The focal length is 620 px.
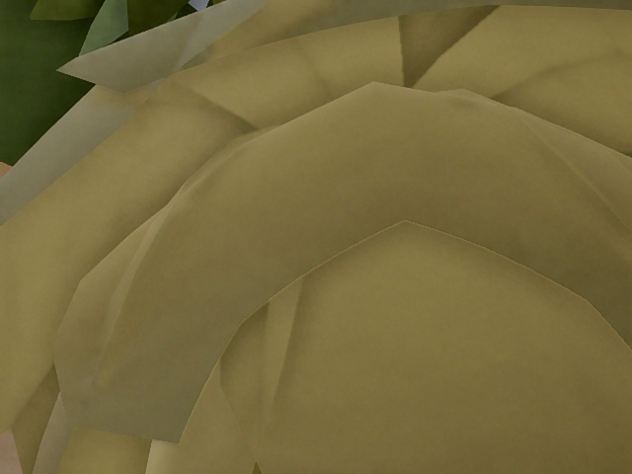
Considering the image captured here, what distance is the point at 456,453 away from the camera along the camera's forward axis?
0.060ft

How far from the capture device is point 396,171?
0.064ft

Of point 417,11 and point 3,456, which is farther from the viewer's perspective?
point 3,456

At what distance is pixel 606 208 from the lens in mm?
20

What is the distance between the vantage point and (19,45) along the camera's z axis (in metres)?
0.084

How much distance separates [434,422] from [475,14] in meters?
0.024

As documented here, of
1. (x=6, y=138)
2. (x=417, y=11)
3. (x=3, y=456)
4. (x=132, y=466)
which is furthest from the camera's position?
(x=3, y=456)

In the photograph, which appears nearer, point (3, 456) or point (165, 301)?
point (165, 301)

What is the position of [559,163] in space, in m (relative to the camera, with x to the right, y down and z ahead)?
(0.008, -0.003, 0.022)

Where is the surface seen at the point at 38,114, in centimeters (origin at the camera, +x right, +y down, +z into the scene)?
(-4.0, -1.8, 8.9)

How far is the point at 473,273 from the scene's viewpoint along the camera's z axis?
24 millimetres

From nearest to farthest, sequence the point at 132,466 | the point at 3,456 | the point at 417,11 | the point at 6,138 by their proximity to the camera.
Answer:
the point at 417,11
the point at 132,466
the point at 6,138
the point at 3,456

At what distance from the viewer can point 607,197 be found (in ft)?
0.061

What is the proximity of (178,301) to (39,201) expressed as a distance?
1.6cm

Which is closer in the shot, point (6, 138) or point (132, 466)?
point (132, 466)

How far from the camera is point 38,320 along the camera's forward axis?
0.037m

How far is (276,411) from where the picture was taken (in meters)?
0.021

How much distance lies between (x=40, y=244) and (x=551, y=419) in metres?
0.028

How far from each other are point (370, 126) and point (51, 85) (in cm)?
7.9

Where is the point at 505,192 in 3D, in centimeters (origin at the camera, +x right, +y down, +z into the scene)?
(0.6, -0.1, 2.0)

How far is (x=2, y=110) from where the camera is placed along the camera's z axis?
87 mm
